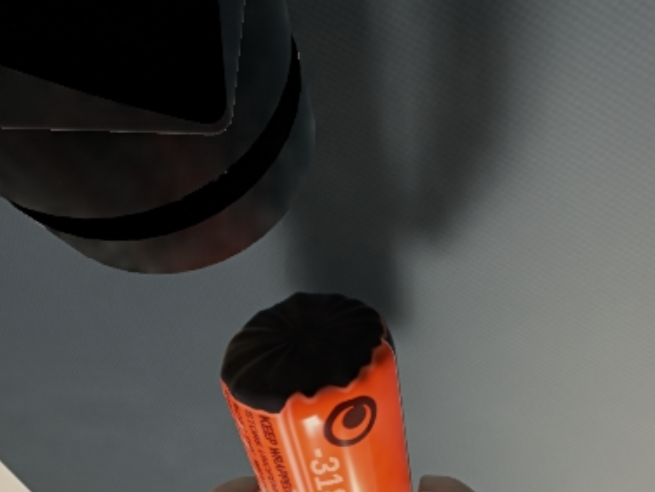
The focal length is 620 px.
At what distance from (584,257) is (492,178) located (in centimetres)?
1.9

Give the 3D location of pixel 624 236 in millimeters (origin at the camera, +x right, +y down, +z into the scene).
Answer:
(44, -1, 89)

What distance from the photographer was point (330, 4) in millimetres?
89

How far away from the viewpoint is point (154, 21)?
1.8 cm

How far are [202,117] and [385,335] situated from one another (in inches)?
2.01

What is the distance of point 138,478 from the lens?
185 millimetres

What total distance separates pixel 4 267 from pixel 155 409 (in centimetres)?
4.6

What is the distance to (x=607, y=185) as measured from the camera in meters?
0.086

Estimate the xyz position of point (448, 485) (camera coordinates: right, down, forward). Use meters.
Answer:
(0.016, 0.032, 0.078)

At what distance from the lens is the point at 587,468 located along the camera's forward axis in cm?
11.7

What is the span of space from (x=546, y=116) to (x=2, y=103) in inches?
3.09

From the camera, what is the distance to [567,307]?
0.325 ft

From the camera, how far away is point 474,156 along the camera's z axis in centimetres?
9.2

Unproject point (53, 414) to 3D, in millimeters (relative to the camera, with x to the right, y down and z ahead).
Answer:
(-75, 48, 179)

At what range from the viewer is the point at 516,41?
0.082 m

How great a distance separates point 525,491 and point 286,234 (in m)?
0.076

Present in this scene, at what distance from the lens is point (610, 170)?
0.279ft
